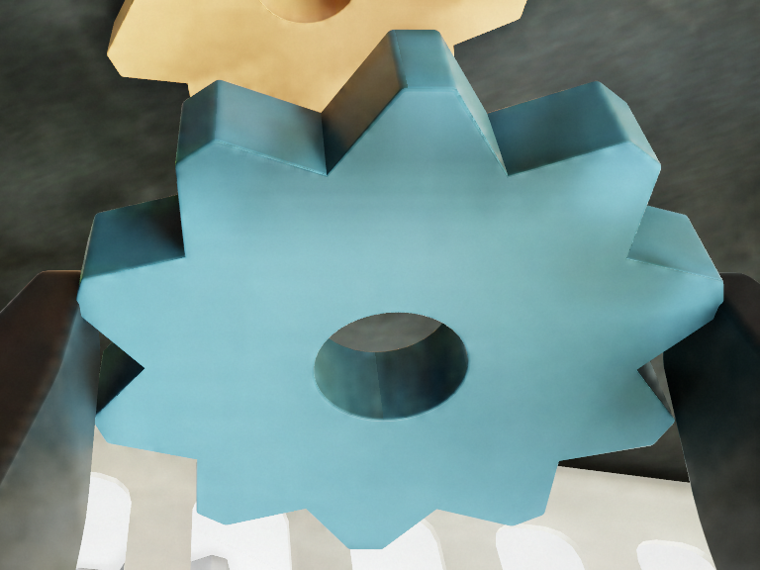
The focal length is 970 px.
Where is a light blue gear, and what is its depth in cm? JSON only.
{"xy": [378, 202], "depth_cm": 7.0}
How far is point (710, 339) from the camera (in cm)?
7.8
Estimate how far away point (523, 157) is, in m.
0.069
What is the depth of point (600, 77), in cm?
13.3
